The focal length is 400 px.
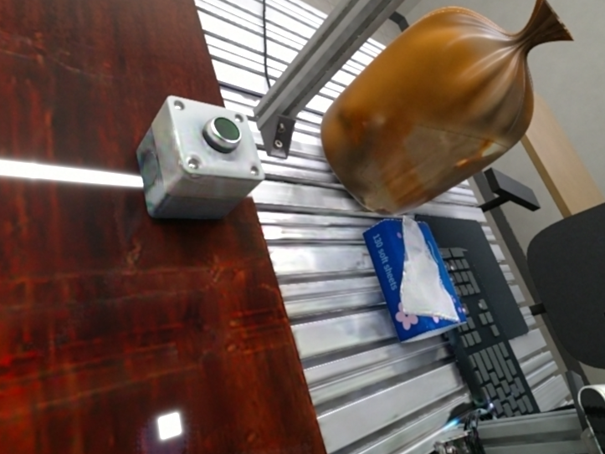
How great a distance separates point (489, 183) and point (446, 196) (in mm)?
485

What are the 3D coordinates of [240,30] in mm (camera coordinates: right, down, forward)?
(-84, -265, 541)

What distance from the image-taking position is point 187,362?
0.976 feet

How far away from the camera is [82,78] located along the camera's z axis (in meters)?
0.35

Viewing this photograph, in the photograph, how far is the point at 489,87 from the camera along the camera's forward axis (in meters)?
0.40

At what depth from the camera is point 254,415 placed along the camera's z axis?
31.1 cm

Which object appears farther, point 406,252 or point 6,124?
point 406,252

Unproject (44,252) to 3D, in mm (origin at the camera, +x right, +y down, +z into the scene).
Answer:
(-173, 17, 271)

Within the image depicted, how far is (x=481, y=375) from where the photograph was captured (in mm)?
493

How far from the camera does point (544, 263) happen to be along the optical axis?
4.177ft

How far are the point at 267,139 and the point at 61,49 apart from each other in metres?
0.21

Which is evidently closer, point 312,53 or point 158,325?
point 158,325

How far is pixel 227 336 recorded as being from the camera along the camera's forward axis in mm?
326

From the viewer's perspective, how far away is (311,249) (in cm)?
43.5

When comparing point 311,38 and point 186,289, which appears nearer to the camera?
point 186,289

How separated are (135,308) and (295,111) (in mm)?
274

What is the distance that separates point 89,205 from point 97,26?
0.655ft
